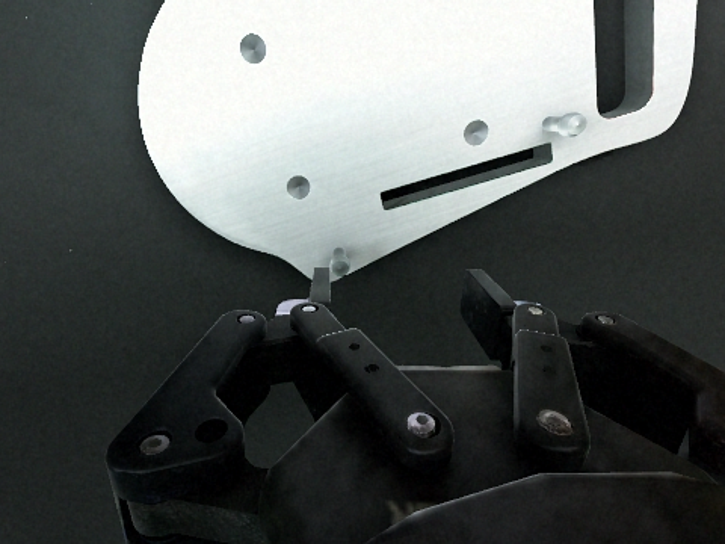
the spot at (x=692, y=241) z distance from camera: 10.7 inches
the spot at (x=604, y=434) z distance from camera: 3.2 inches
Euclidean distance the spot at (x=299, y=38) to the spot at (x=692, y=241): 10.8 inches
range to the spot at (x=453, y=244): 10.1 inches
